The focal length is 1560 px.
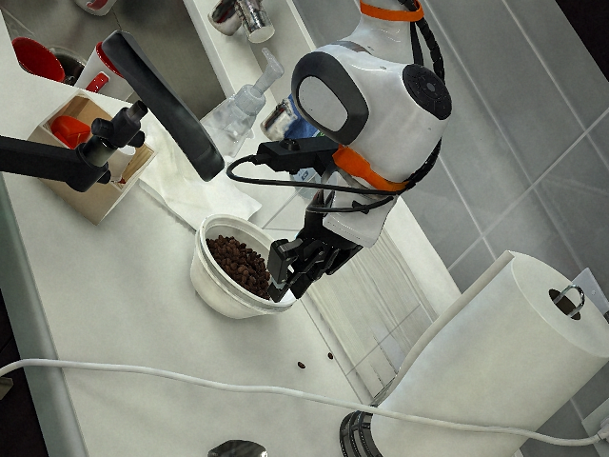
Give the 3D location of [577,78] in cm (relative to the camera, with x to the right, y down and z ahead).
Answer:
(35.5, -19.5, 202.4)

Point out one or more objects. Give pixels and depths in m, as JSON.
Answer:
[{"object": "white cable", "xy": [407, 417], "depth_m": 1.798}, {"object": "chrome fixture", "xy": [261, 30], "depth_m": 2.423}]

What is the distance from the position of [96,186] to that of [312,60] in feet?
1.128

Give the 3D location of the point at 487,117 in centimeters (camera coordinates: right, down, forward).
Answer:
(25.0, -15.2, 212.8)

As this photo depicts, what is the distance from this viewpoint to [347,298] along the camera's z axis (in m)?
2.074

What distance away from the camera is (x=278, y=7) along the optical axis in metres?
2.493

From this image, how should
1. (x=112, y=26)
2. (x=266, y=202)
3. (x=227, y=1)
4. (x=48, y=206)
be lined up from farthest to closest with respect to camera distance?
(x=112, y=26), (x=227, y=1), (x=266, y=202), (x=48, y=206)

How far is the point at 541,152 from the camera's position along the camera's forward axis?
6.707ft

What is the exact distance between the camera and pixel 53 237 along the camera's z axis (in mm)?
1856

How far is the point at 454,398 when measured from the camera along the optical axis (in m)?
1.829

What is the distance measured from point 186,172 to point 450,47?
42.0 centimetres

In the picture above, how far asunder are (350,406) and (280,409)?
0.146 m

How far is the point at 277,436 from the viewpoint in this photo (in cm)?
186.0

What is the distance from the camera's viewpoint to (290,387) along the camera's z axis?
194.7 centimetres

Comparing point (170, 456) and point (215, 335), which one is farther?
point (215, 335)

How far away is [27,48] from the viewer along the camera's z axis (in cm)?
224.7

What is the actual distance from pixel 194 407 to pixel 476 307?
1.144 feet

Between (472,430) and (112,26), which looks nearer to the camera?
(472,430)
